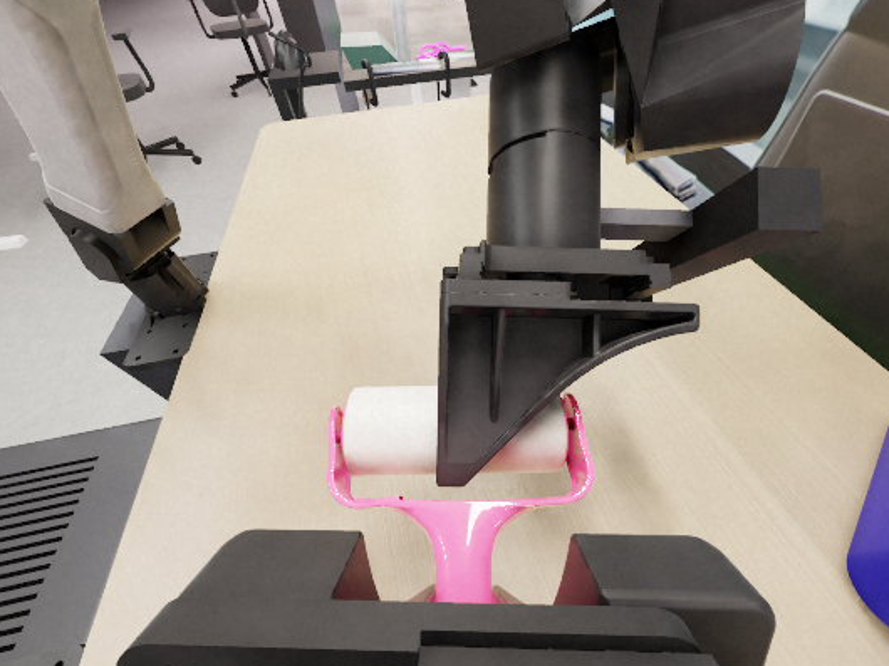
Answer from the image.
The forward offset of the white cylindrical roll at (371, 420) from the gripper's fingertips along the approach axis is 1 in.
Horizontally, the white cylindrical roll at (371, 420) is offset from the gripper to the left.
